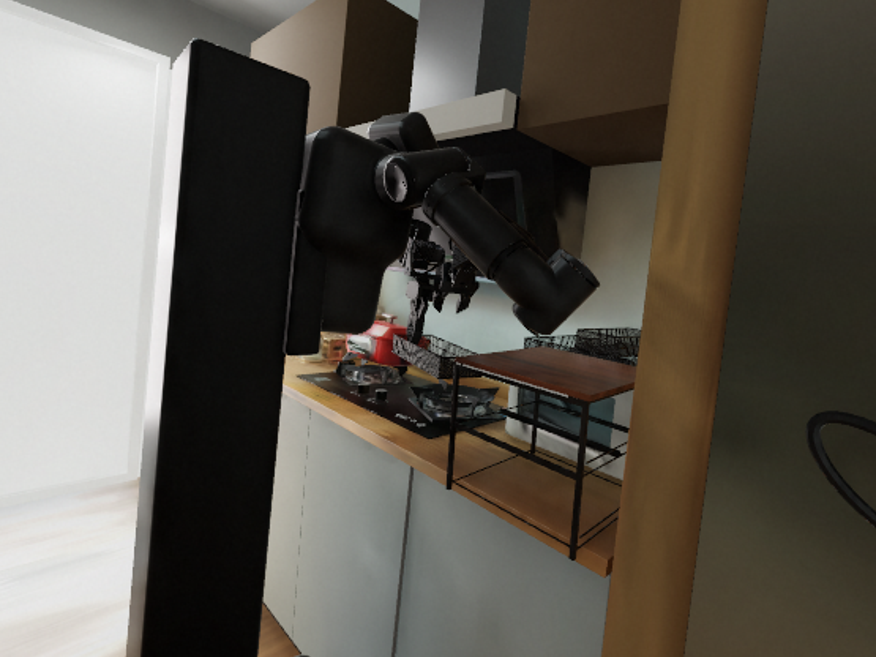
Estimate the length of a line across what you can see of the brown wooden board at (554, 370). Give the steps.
Real span ≈ 31.6 cm
Edge pixels: (475, 353), (631, 388)
Apparent span = √((631 - 475)² + (388 - 353)²) = 160 px
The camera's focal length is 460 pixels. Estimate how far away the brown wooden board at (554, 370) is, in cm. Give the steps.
Depth = focal length × real span / apparent span = 460 × 31.6 / 160 = 90.8 cm
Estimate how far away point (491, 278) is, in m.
0.719
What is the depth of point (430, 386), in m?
1.489
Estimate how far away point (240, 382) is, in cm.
75.5
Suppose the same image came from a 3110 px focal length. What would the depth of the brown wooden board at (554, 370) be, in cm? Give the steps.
Depth = focal length × real span / apparent span = 3110 × 31.6 / 160 = 614.2 cm
